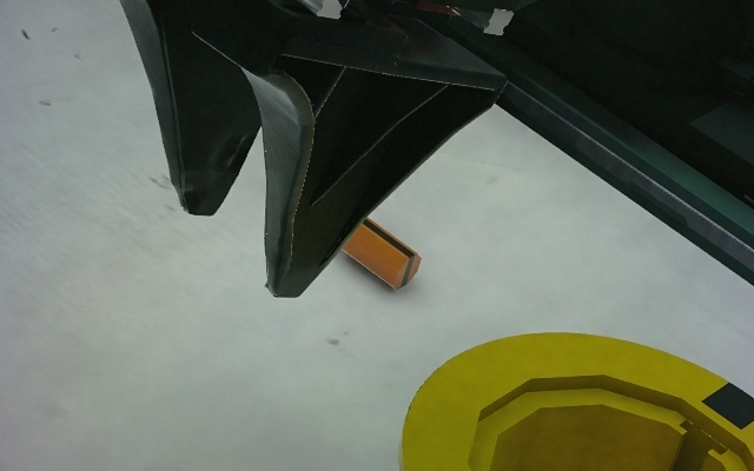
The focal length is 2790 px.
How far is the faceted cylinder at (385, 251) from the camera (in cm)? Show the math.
Real span ≈ 1.3 cm
Opposite edges: (371, 271), (396, 237)
Span in pixels = √((396 - 371)² + (271 - 237)²) = 42 px
Distance = focal length × real span / span in pixels = 2790 × 1.3 / 42 = 86.4 cm
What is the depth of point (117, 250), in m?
0.873
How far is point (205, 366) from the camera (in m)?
0.838
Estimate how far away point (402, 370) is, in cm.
85.8
